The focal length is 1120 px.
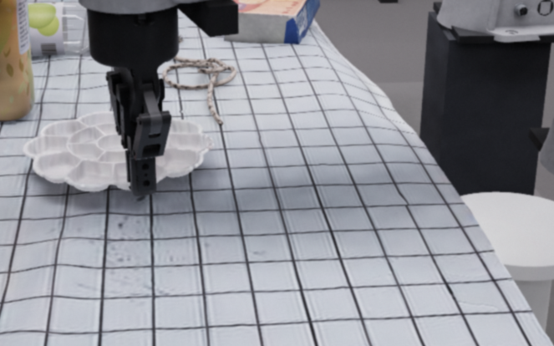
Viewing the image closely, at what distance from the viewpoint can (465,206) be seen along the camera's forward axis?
1024 millimetres

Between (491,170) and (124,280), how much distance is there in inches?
32.31

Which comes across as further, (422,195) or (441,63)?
(441,63)

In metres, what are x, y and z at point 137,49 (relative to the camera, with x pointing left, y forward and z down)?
(0.113, 0.904, -0.100)

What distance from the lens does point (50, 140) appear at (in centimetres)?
108.9

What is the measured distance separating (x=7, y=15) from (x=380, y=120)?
41.3cm

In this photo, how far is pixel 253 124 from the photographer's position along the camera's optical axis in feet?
3.942

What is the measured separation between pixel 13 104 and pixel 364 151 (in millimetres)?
374

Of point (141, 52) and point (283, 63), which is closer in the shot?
point (141, 52)

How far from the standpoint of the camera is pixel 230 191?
104.5cm

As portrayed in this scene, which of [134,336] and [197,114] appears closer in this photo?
[134,336]

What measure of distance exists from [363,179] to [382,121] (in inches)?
6.56

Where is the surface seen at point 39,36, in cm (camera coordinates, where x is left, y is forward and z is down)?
(29.1, 136.7, -16.7)

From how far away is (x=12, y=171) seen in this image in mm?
1078

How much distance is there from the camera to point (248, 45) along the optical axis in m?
1.460

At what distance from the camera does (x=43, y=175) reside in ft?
3.299

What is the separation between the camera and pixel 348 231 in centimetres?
97.3
